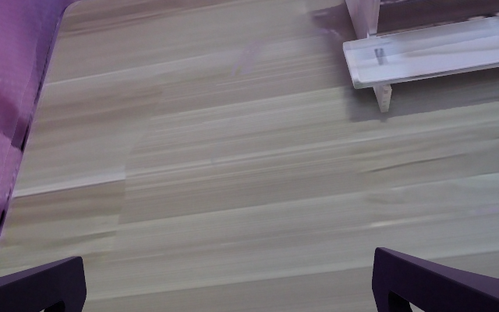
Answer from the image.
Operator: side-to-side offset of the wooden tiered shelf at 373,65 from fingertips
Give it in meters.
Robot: right 0.136 m
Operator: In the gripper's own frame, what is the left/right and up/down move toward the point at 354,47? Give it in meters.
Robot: right 0.121 m and up 0.048 m
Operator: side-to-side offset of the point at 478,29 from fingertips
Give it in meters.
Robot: right 0.249 m
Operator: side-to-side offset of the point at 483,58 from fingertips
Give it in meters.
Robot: right 0.241 m
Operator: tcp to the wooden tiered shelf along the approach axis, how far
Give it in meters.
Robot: 0.337 m
